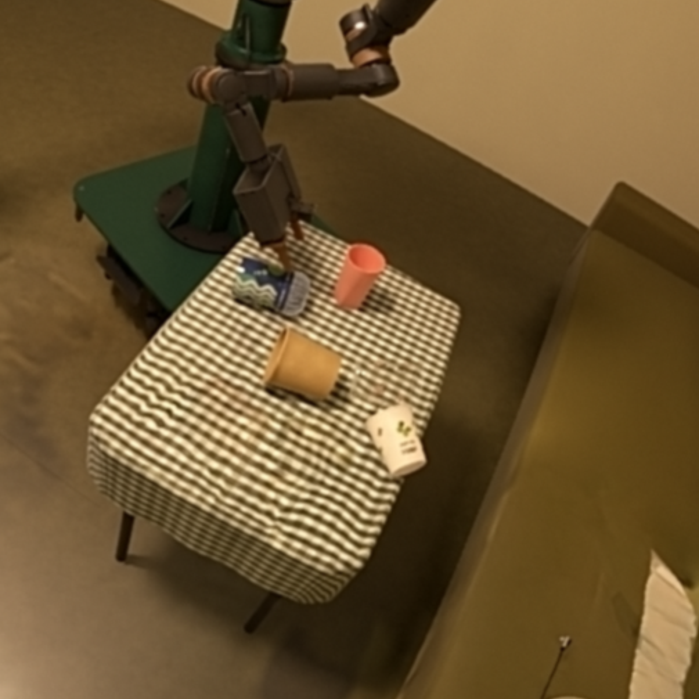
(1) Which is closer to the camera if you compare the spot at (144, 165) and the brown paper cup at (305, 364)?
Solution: the brown paper cup at (305, 364)
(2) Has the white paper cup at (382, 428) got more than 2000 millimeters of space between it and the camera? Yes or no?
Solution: no
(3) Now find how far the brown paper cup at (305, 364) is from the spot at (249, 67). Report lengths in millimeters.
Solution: 608 millimeters
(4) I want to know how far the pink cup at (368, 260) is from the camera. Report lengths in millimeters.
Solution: 1184 millimeters
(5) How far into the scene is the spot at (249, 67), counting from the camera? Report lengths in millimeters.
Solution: 1244 millimeters
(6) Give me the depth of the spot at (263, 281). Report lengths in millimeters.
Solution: 1096 millimeters
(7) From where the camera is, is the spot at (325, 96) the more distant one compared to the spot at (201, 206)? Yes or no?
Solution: no
